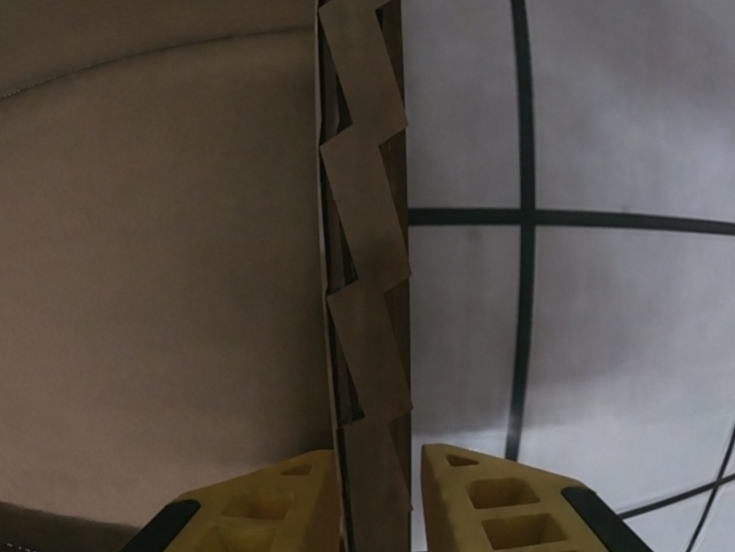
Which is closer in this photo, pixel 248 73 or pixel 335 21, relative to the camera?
pixel 335 21

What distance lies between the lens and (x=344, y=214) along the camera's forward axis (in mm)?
39

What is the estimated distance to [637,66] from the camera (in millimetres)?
88

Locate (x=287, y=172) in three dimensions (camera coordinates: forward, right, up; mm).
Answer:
(88, -17, 22)

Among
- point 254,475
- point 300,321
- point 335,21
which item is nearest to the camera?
point 335,21

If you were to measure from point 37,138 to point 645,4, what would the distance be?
16.5 cm

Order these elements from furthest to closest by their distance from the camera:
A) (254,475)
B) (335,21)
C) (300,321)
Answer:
(300,321), (254,475), (335,21)

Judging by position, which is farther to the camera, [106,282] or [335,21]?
[106,282]

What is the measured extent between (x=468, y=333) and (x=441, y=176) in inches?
1.46

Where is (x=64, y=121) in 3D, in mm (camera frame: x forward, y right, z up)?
(83, -75, 39)

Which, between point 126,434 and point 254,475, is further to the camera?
point 126,434

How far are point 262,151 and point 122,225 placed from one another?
37 millimetres

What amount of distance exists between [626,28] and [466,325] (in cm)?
9.2

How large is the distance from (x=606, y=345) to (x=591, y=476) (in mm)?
44

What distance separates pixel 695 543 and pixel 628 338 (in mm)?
125

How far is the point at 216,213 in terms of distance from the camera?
0.089 meters

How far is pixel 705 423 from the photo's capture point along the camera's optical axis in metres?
0.108

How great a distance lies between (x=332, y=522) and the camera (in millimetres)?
76

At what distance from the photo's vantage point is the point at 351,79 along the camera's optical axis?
0.037 m

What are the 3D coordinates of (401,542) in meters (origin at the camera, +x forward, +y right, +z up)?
(0.047, 0.004, -0.034)

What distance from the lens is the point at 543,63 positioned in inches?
3.46

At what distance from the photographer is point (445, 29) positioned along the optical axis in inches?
3.38

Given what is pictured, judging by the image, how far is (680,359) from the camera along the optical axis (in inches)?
4.05
